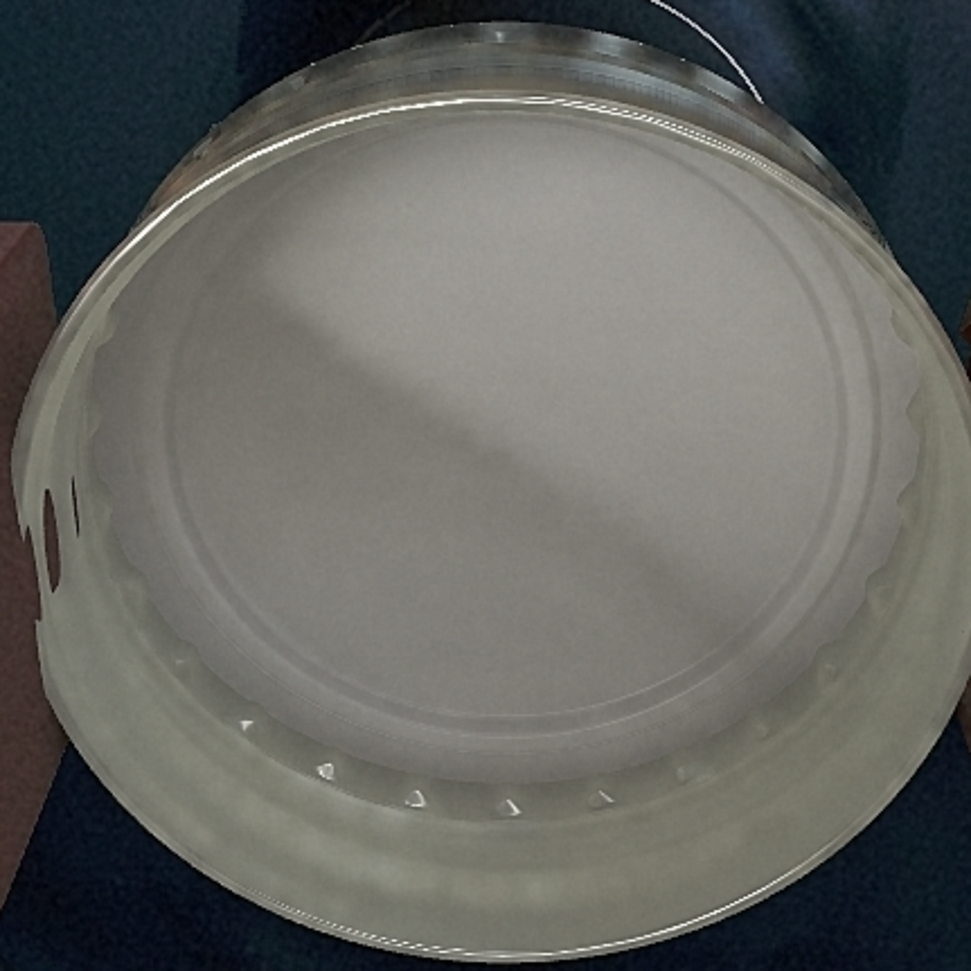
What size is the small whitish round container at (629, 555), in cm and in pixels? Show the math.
Real span ~ 3.9 cm
Opposite edges: (133, 226), (894, 796)
Span in pixels = sqrt((894 - 133)**2 + (796 - 226)**2) = 951 px
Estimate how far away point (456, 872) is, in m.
0.083
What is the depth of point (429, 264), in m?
0.078
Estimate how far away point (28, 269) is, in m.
0.071
